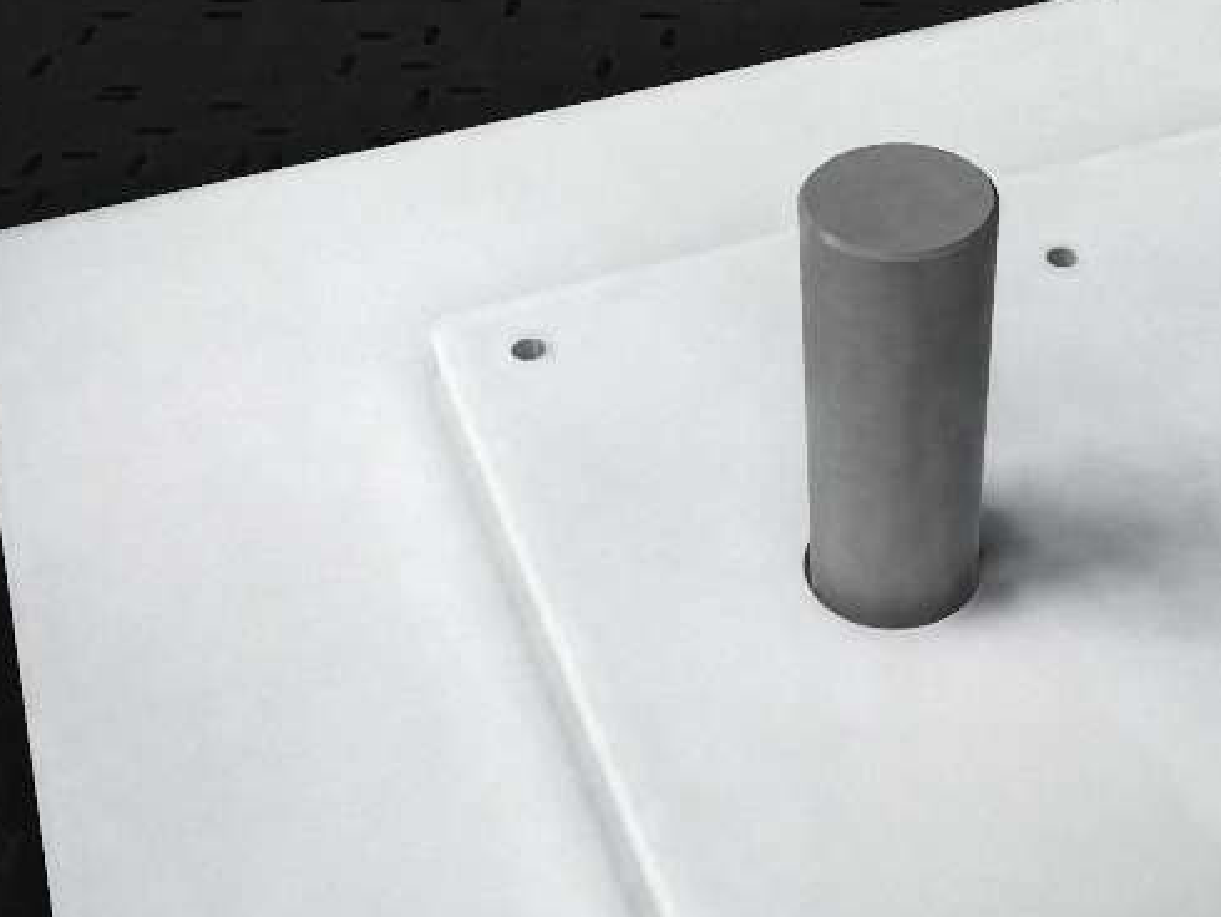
- What is the real-world size of the grey peg seen at (893,297) at its longest? Measure in centimeters. Round it.
- 5 cm
- Does the grey peg seen at (893,297) measure less than 4 cm from side to side? (yes/no)
- yes
